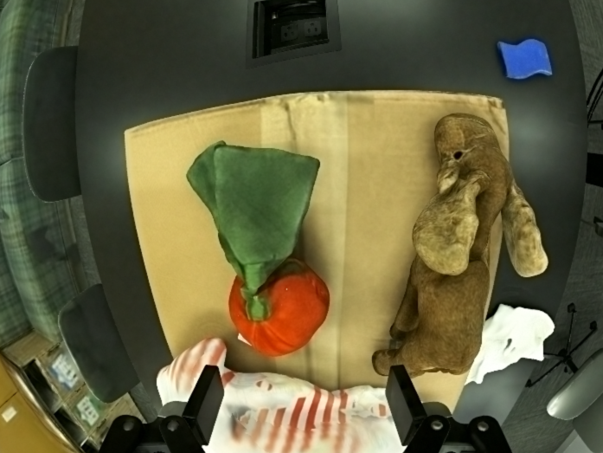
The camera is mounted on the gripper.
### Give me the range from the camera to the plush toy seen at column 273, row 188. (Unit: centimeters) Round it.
17 cm

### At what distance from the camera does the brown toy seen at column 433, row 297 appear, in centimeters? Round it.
16 cm

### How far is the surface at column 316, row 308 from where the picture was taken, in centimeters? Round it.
19 cm

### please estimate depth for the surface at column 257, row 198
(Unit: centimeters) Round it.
17 cm

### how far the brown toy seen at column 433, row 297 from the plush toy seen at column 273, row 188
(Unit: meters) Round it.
0.12 m

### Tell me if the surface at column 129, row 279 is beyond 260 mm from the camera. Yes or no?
yes

